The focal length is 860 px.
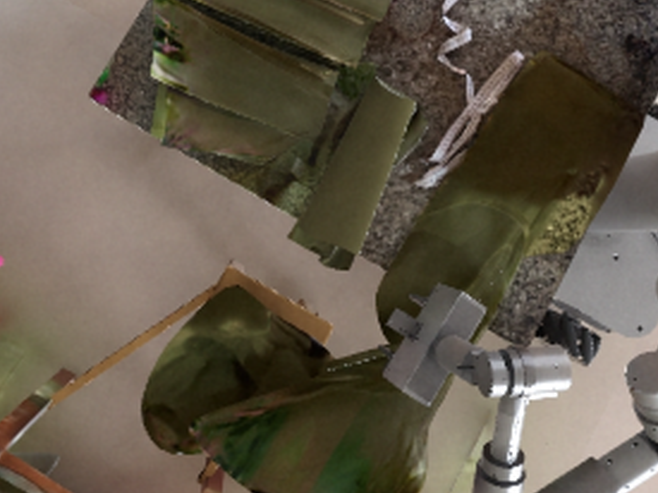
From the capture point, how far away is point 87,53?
2156 millimetres

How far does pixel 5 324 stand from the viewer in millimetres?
2142

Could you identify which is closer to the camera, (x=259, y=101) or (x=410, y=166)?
(x=259, y=101)

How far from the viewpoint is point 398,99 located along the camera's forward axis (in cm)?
138.0

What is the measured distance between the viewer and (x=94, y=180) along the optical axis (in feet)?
7.09

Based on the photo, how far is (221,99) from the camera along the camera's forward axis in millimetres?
1341

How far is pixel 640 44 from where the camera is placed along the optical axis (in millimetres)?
1548

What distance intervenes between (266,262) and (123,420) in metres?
0.52

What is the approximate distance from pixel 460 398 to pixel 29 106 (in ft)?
4.34

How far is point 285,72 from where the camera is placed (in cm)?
137.1

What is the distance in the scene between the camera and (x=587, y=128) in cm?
152.6

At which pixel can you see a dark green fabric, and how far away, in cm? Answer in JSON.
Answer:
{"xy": [546, 123], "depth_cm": 151.8}

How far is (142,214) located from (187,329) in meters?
0.59

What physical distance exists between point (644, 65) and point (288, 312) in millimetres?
832

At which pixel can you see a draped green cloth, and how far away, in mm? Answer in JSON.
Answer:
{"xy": [290, 455], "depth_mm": 1590}

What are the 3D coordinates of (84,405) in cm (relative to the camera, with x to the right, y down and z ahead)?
(-59.4, 38.2, 216.4)

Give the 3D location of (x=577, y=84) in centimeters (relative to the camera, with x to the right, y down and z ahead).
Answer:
(45.0, -29.3, 152.4)
